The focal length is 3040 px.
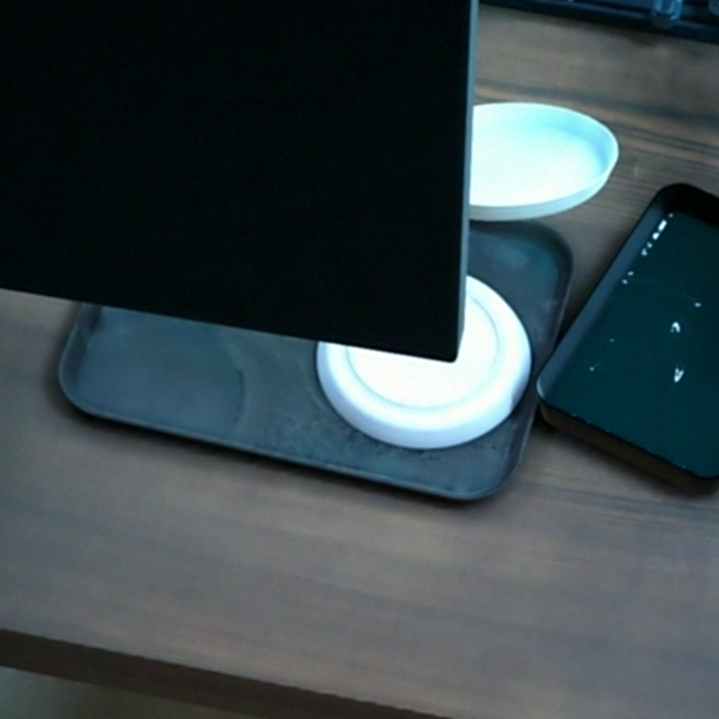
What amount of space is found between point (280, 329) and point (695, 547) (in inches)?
30.73

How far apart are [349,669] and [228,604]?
11.7 cm

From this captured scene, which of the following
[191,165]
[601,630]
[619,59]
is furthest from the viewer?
[619,59]

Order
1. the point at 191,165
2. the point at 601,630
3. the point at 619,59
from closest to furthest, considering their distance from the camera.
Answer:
the point at 191,165
the point at 601,630
the point at 619,59

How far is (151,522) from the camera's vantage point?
2.543m

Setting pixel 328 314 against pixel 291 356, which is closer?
pixel 328 314

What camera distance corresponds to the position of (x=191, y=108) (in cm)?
167.7

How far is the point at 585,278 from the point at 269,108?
41.30 inches

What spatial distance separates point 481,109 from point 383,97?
0.971 meters

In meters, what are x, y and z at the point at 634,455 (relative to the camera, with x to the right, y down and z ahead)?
(0.231, 0.081, 2.549)

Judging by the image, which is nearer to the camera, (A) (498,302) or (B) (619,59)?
(A) (498,302)

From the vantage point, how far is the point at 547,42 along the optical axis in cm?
283.0

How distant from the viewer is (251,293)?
5.951ft

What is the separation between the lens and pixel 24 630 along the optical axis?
248.6 cm

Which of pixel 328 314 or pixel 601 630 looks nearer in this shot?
pixel 328 314

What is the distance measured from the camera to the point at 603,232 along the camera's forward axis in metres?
2.707

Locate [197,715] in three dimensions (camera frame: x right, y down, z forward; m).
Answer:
(-0.176, 0.386, 3.296)

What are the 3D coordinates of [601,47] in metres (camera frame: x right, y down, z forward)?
(0.225, -0.290, 2.826)

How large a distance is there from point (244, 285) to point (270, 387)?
809mm

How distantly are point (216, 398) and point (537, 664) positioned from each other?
37.1cm

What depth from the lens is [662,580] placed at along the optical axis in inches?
98.78

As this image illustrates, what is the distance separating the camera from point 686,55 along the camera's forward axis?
9.254ft

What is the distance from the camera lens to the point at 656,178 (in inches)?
107.91
